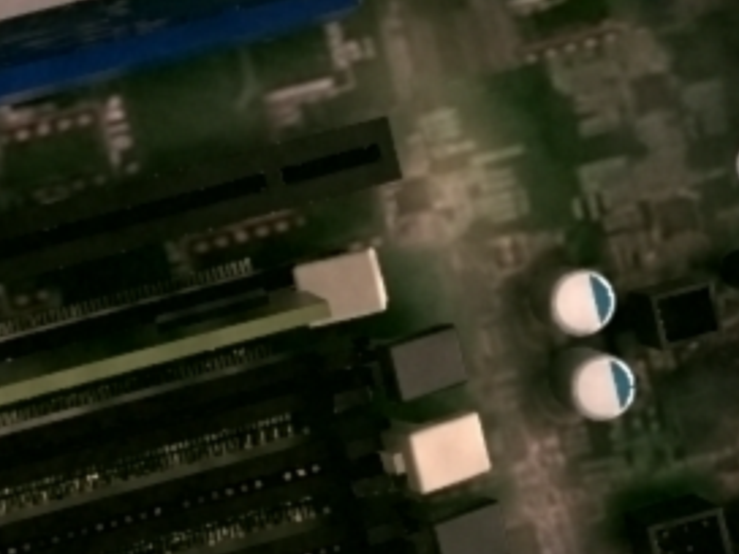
> How far is the point at <582, 514> from me, looking through this camera? Give it in cm.
around 16.6cm
> At what distance from the camera does the point at <509, 365> appear? Give it in cm.
around 16.3cm
> Between the point at <645, 346> and the point at <517, 327>, what's the distance? Give it in cm.
around 1.6cm
> The point at <264, 28> from the point at <47, 525>, distance? Give it in cm.
around 6.3cm
> Along the viewing direction, how far away is the point at <47, 525>? Give it in cm.
around 14.8cm
